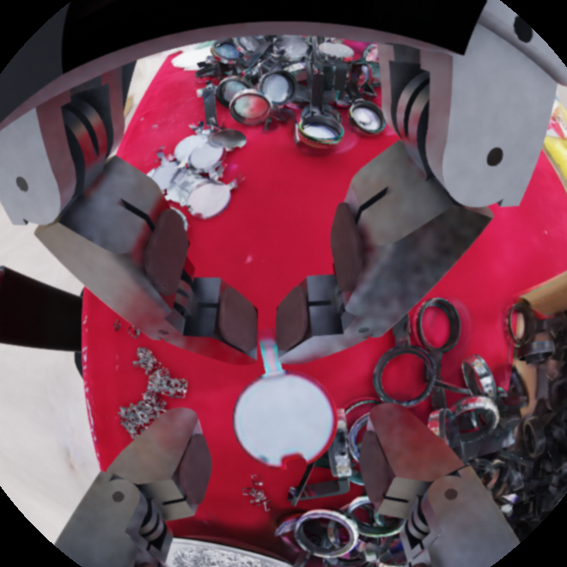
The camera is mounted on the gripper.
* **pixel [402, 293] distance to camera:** 7.4 centimetres
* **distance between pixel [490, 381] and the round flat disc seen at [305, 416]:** 21.2 centimetres
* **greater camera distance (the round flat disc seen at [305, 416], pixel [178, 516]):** The round flat disc seen at [305, 416]
